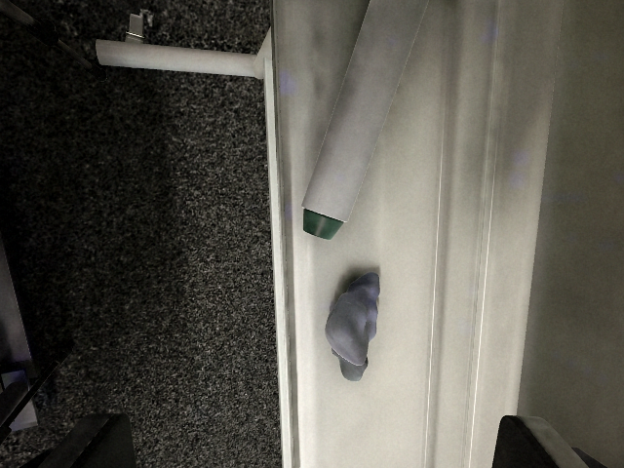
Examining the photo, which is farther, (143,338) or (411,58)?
(143,338)

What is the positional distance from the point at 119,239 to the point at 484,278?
75.3 centimetres

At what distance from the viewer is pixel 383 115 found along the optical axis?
0.115m

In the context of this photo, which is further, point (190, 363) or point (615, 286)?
point (190, 363)

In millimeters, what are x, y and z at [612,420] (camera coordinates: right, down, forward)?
(324, 201, 368)

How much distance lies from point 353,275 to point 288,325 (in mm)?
34

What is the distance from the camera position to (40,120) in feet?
2.100

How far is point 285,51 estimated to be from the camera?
0.118 meters

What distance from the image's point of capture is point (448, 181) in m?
0.144

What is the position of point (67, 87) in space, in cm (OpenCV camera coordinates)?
(-45.9, -27.6, 64.2)

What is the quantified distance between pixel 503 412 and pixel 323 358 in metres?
0.080

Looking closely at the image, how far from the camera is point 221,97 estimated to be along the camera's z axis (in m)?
0.721

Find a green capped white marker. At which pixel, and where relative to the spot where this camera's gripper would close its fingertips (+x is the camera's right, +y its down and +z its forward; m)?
[338, 186], offset (0.009, -0.056, 0.042)

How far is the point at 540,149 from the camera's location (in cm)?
12.5

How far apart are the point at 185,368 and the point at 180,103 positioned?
597 mm

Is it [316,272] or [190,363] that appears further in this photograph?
[190,363]

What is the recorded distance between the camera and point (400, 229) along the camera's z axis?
0.480 feet

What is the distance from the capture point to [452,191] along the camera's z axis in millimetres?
142
